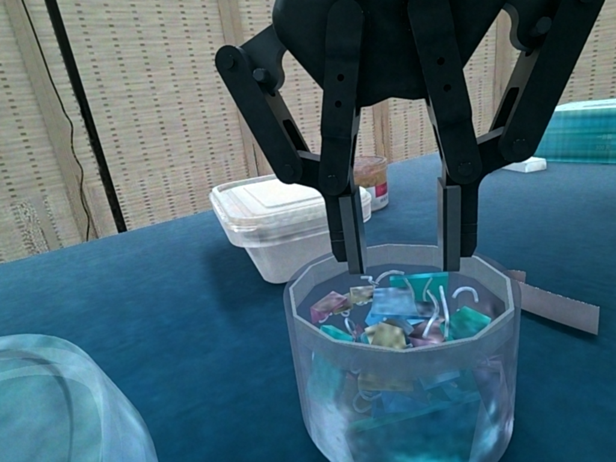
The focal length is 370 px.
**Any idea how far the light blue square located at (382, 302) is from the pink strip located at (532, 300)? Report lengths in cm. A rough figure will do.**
12 centimeters

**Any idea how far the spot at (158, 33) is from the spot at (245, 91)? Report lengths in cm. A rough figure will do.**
98 centimeters

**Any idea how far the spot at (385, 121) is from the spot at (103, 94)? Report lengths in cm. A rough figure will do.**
88 centimeters

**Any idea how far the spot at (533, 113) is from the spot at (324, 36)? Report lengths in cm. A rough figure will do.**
8 centimeters

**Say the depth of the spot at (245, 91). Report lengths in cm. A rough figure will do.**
15 centimeters

